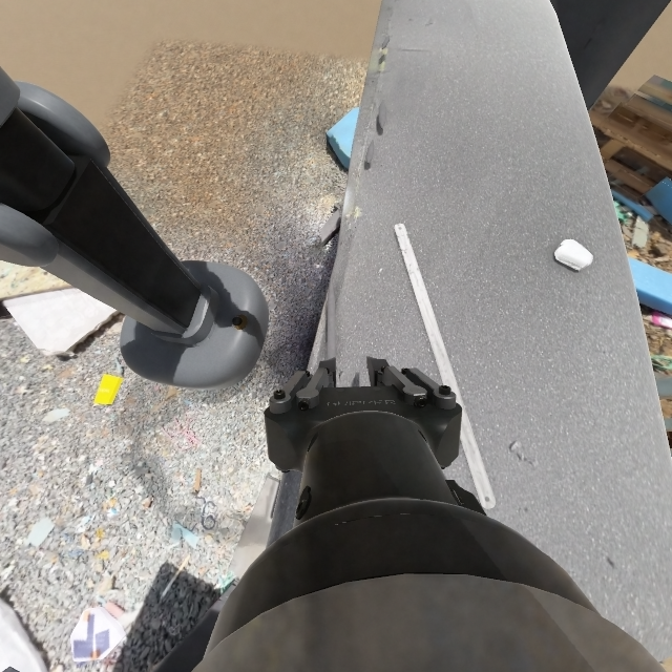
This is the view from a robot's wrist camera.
### Depth to the long flat whitish strip near (482, 484), please.
0.223 meters

### Depth to pixel (233, 320), please.
1.007 meters

### Depth to pixel (32, 119), please.
0.414 meters

### Depth to pixel (57, 235), please.
0.445 meters

### Depth to pixel (394, 382), please.
0.143 meters

